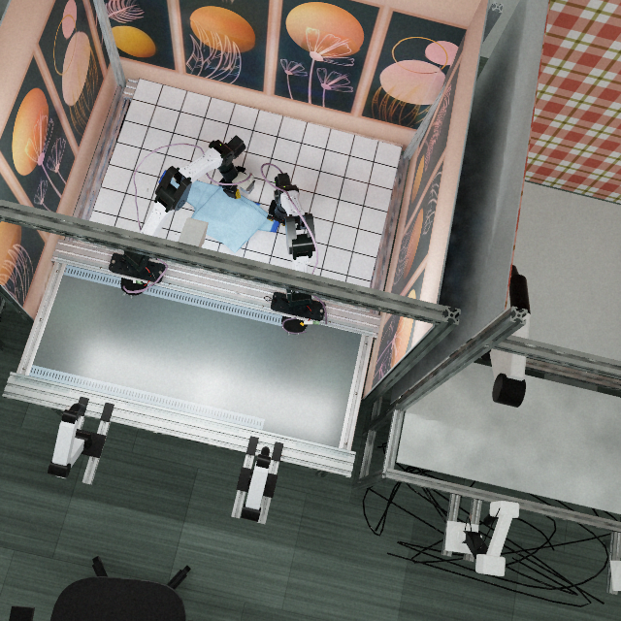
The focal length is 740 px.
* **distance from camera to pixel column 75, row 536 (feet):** 10.4
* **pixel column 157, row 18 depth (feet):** 8.6
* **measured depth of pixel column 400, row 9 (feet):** 7.6
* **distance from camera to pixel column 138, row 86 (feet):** 9.8
